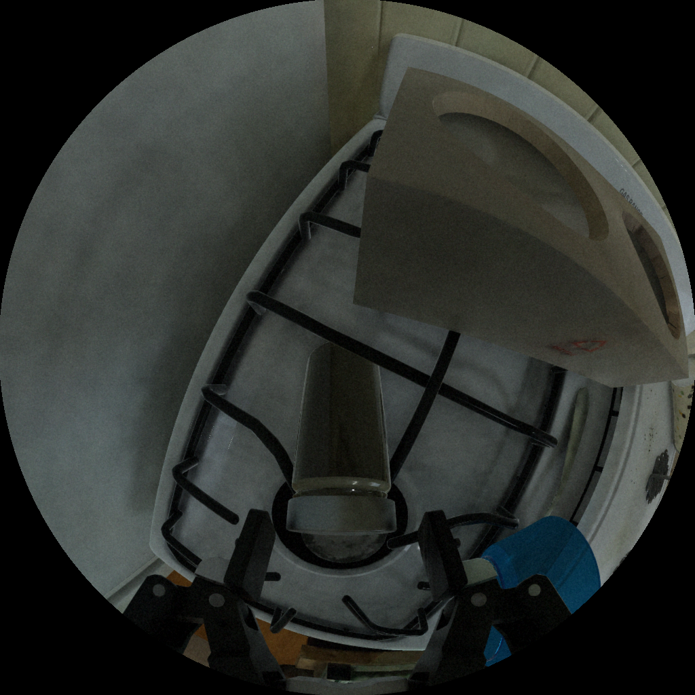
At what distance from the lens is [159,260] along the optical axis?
0.381ft

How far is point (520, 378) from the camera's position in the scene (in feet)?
0.53

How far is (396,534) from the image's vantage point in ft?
0.62

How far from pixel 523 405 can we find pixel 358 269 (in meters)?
0.17

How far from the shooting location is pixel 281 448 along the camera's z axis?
10.4 centimetres

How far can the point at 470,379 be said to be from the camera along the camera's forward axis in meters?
0.16

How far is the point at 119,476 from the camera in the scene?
118 mm

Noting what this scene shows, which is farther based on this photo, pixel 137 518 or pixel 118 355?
pixel 137 518

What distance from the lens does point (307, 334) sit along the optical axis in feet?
0.54

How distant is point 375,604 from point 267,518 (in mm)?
182

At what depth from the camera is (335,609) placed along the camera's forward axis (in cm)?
12.2

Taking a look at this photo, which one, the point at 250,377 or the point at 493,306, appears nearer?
the point at 493,306

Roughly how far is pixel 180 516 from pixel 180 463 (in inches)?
2.37

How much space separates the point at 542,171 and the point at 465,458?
0.20m

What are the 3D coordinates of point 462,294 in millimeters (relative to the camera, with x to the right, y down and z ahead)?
(39, -18, 74)

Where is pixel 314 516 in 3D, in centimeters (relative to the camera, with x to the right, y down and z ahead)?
(-1.1, 5.7, 6.6)

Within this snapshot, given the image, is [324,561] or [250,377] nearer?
[250,377]
